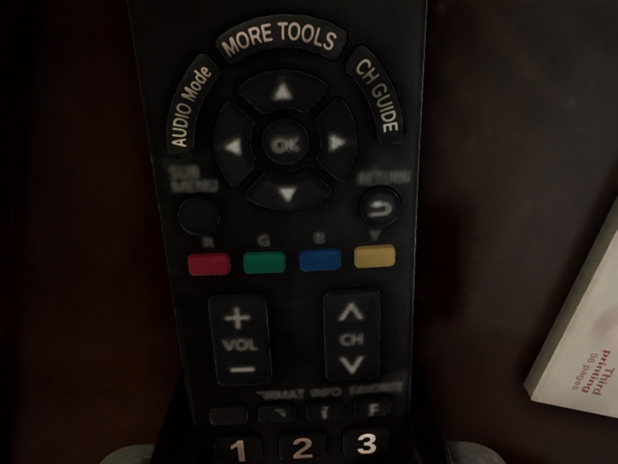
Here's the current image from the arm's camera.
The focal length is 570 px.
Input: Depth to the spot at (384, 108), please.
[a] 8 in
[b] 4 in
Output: b
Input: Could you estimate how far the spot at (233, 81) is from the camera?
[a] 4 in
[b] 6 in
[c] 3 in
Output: a
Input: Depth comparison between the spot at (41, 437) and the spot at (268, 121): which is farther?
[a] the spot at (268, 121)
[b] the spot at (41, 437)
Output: b
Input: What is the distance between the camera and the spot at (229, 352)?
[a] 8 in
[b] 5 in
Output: b
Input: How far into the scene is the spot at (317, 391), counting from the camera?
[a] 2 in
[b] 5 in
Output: b
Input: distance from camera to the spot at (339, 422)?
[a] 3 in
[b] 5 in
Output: b
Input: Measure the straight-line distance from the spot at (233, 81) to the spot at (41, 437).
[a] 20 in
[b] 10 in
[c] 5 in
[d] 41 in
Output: c
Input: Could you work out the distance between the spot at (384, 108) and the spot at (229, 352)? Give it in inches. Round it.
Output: 2 in.
